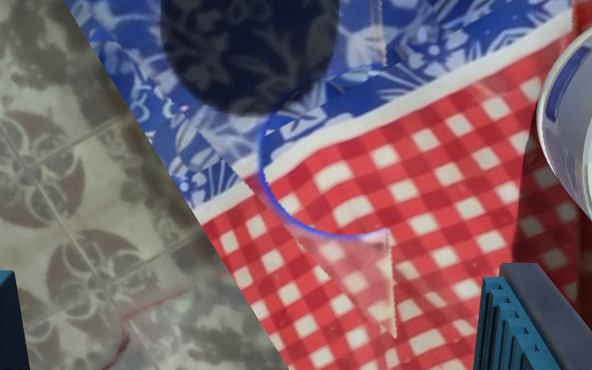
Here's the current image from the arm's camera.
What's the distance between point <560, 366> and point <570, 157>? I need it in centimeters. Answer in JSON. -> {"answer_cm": 14.5}
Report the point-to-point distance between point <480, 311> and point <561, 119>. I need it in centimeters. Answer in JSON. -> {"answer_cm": 14.0}
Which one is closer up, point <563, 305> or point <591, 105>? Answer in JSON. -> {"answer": "point <563, 305>"}
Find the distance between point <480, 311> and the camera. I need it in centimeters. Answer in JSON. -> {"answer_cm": 10.5}
